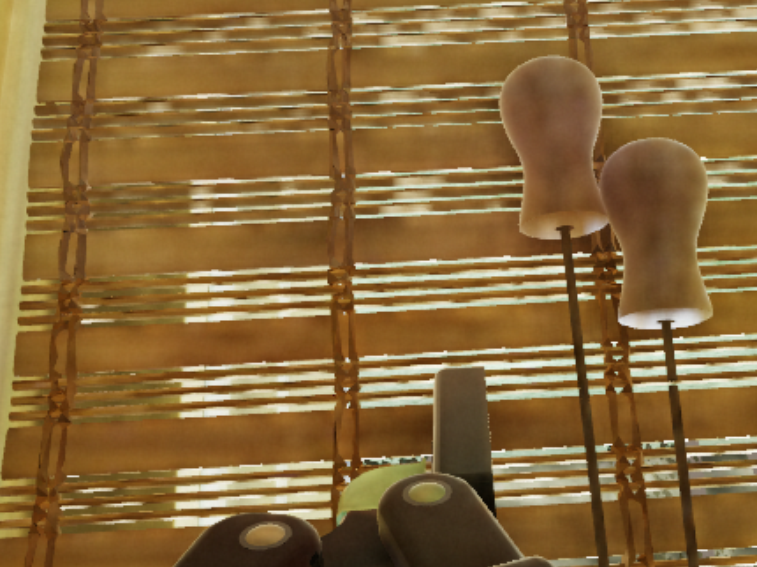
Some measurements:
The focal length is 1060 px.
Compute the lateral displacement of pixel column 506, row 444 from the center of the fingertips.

1.9 cm left.

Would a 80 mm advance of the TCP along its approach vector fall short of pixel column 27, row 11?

No.

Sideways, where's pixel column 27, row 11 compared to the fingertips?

11.6 cm left.

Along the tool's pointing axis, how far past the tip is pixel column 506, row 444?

1.2 cm.

